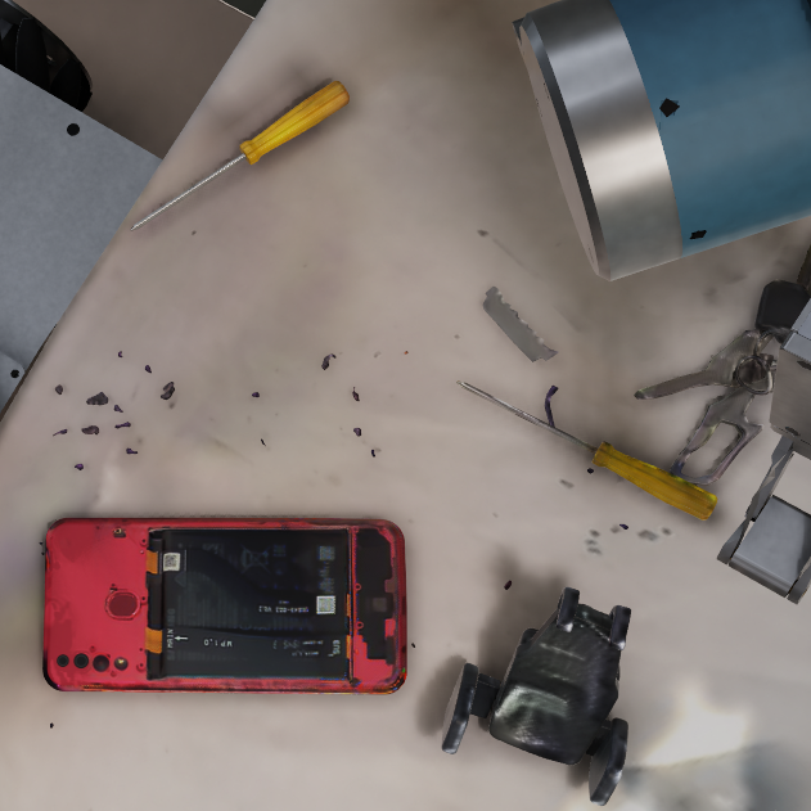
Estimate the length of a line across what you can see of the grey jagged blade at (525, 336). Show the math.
Actual size ≈ 4.1 cm
Opposite edges: (487, 297), (548, 359)
Size in the image = √((548 - 487)² + (359 - 297)²) = 87 px
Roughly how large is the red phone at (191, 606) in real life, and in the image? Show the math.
Actual size ≈ 16.7 cm
Opposite edges: (44, 606), (407, 606)
Size in the image = 407 - 44 = 363 px
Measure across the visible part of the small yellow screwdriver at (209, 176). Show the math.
Actual size ≈ 12.2 cm
Opposite edges: (131, 227), (345, 89)
Size in the image = √((345 - 131)² + (227 - 89)²) = 255 px
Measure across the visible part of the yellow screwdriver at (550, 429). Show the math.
Actual size ≈ 12.9 cm
Opposite edges: (456, 382), (713, 510)
Size in the image = √((713 - 456)² + (510 - 382)²) = 287 px
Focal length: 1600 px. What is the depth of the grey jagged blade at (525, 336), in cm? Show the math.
Depth = focal length · actual size / size in the image = 1600 · 4.1 / 87 = 75.4 cm
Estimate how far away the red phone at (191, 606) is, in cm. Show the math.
Depth = focal length · actual size / size in the image = 1600 · 16.7 / 363 = 73.6 cm
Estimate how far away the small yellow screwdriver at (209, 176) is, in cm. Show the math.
Depth = focal length · actual size / size in the image = 1600 · 12.2 / 255 = 76.5 cm
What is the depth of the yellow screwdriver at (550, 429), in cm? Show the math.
Depth = focal length · actual size / size in the image = 1600 · 12.9 / 287 = 71.9 cm
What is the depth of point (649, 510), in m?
0.735
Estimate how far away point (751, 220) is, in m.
0.326
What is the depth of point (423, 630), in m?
0.735
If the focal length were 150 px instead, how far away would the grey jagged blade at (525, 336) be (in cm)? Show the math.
Depth = focal length · actual size / size in the image = 150 · 4.1 / 87 = 7.1 cm
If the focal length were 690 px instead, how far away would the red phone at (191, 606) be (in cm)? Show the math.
Depth = focal length · actual size / size in the image = 690 · 16.7 / 363 = 31.7 cm
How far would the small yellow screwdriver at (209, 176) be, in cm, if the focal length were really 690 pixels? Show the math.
Depth = focal length · actual size / size in the image = 690 · 12.2 / 255 = 33.0 cm
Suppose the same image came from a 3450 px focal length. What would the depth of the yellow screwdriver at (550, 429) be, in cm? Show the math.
Depth = focal length · actual size / size in the image = 3450 · 12.9 / 287 = 155.1 cm
